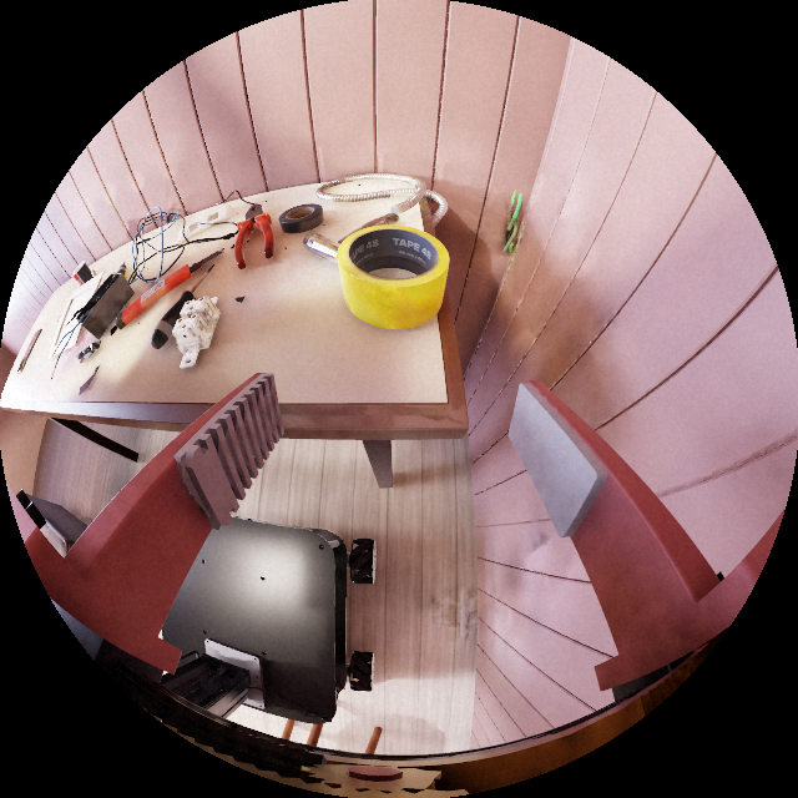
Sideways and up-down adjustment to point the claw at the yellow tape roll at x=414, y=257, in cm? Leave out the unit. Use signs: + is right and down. 1.3, -5.3
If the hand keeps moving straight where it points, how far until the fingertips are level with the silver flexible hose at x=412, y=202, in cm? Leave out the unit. 33.2
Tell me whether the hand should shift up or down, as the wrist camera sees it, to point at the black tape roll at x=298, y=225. up
